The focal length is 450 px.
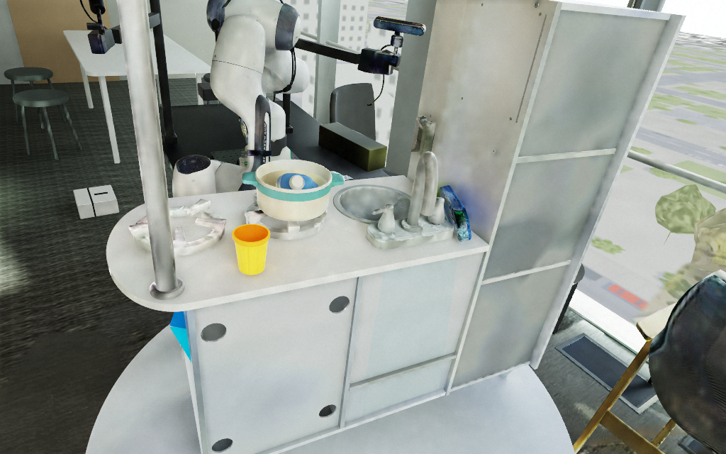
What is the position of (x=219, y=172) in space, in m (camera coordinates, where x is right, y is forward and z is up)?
(-0.319, 1.004, 0.121)

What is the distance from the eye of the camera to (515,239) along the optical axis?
0.816 meters

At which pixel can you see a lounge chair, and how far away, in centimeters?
(695, 355), 133.4 centimeters

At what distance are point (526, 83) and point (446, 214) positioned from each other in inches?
10.57

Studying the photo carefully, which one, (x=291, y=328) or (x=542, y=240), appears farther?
(x=542, y=240)

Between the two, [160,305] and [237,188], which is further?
[237,188]

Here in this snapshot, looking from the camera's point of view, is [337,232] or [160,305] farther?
[337,232]

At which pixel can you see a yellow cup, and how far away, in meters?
(250, 256), 0.614 meters

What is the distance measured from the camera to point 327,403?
0.820m

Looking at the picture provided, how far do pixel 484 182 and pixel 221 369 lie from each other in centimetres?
51.4

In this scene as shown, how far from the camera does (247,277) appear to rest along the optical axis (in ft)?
2.061

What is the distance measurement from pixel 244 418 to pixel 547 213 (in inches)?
24.90

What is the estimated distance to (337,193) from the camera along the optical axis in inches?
34.81

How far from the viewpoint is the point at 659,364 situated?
5.078 ft

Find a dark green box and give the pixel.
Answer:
(334, 140)

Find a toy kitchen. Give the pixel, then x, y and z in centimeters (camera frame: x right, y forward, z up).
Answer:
[372, 327], at (1.6, 76.5, -17.0)

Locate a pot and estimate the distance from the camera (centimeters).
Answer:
(284, 199), 69.2 centimeters

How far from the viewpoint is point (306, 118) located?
2227 mm

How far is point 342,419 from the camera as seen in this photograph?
0.849 m

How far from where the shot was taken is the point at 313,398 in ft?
2.606

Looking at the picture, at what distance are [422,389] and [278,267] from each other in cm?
46.5

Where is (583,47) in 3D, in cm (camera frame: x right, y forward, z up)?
(32.1, 65.9, 26.1)
